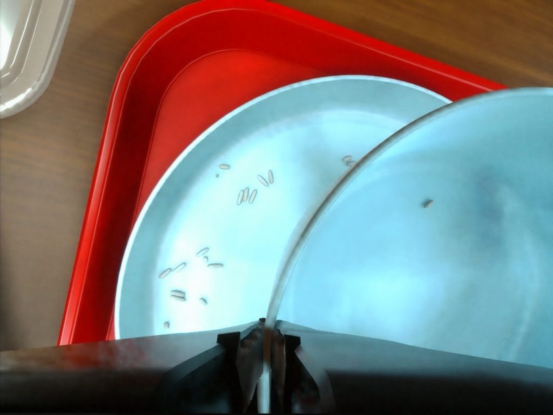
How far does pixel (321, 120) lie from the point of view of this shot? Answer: Approximately 6.4 in.
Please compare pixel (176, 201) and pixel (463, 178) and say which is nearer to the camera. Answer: Pixel (463, 178).
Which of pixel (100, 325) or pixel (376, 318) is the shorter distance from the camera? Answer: Pixel (376, 318).
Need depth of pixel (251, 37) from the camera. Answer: Approximately 5.9 in.
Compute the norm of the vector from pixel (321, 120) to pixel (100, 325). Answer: Approximately 4.8 in.
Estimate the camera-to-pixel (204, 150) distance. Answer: Approximately 5.7 in.
